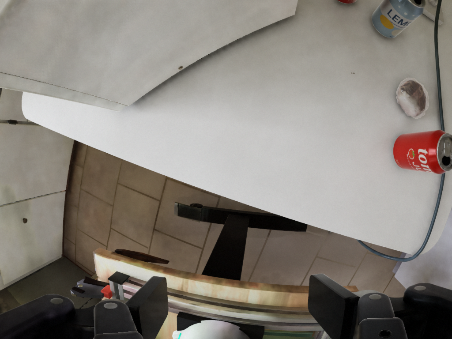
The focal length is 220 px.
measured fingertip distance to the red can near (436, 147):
31.6 centimetres
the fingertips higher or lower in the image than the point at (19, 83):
lower
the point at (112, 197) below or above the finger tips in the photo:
above
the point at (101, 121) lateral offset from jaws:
26.7 centimetres left
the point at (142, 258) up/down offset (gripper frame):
9.3 centimetres down
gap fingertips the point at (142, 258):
44.2 centimetres
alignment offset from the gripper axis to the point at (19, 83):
23.4 centimetres left, 16.4 centimetres up
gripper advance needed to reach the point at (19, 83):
2.3 centimetres
